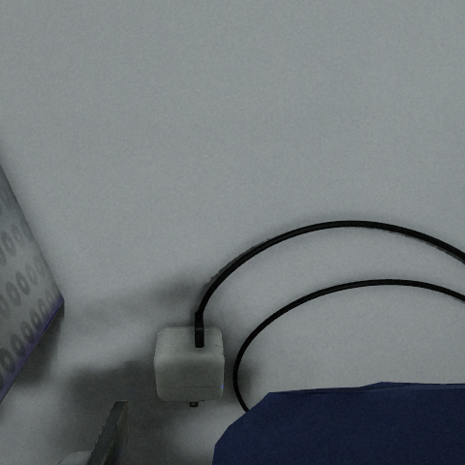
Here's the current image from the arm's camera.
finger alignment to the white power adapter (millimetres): left by 2 / up by 4
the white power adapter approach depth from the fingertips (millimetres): 24
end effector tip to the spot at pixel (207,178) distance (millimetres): 124
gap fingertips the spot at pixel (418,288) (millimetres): 161
